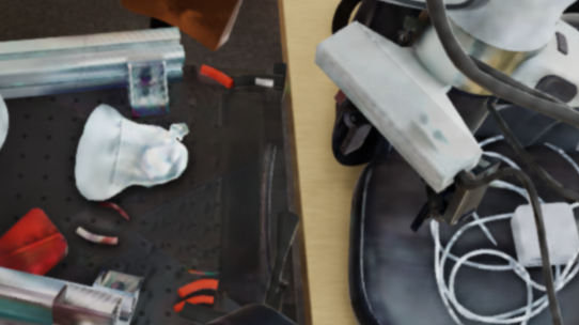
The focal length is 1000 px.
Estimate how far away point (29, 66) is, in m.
1.053
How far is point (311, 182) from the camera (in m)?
1.078
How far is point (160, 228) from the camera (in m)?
1.013
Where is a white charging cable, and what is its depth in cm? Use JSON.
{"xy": [520, 274], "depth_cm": 97.6}
